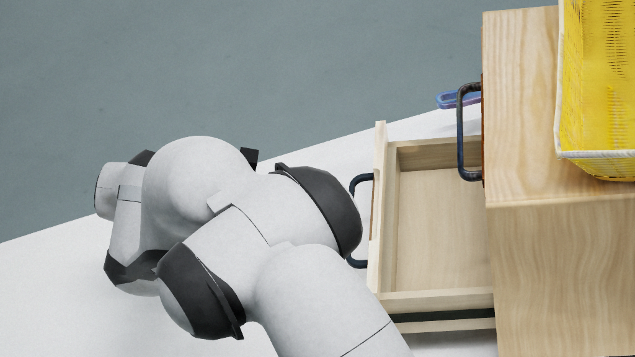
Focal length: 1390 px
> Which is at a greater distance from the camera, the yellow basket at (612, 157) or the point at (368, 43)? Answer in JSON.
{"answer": "point at (368, 43)"}
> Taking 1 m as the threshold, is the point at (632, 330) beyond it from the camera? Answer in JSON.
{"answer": true}
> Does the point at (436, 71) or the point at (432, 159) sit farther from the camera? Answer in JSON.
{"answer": "point at (436, 71)"}
